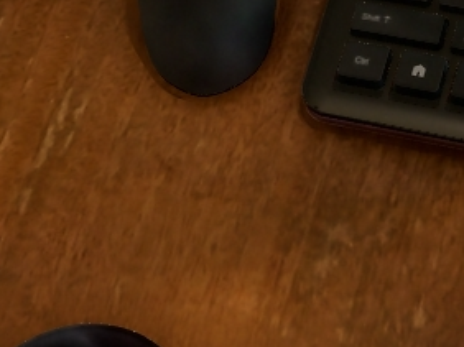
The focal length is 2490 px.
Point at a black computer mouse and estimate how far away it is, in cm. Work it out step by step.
Position in the image: (198, 38)
Endpoints: (138, 6), (279, 6)
Apparent size = 279 - 138 = 141 px
Real size ~ 5.9 cm
Depth = focal length * real size / apparent size = 2490 * 5.9 / 141 = 104.2 cm
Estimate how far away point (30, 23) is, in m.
1.064
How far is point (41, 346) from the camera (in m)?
0.941
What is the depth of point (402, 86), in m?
1.008
